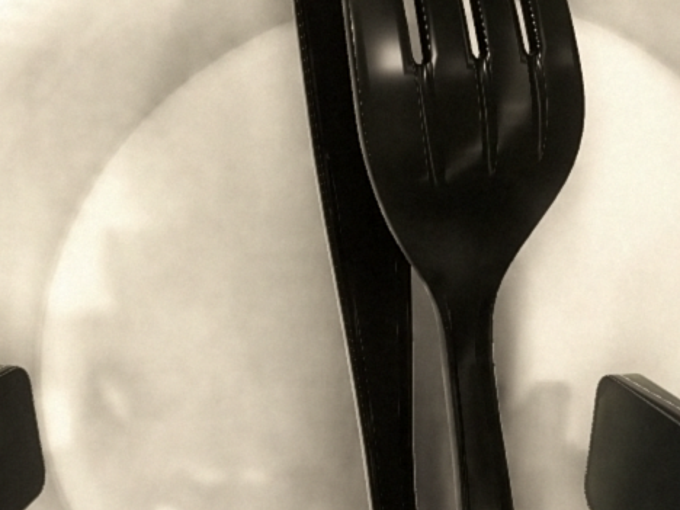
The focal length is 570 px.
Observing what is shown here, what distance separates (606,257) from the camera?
3.58 inches

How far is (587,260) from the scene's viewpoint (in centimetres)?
9.1

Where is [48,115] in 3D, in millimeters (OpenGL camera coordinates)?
(-46, 22, -81)

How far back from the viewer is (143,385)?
0.095 meters

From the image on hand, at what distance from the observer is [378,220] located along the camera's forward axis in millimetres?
75

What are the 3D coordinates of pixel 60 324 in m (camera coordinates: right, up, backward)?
(-0.051, -0.013, -0.095)

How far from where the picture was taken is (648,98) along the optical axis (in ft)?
0.287

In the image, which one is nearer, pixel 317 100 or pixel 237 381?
pixel 317 100

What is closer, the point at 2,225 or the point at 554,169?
the point at 554,169

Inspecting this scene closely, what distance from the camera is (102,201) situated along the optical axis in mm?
92

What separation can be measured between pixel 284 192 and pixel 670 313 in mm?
72

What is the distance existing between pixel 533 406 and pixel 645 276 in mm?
30

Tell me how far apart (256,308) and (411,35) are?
51mm

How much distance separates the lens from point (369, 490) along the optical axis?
8.1cm

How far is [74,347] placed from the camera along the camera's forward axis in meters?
0.095

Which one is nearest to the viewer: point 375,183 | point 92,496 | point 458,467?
point 375,183

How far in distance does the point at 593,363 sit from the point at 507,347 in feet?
0.055
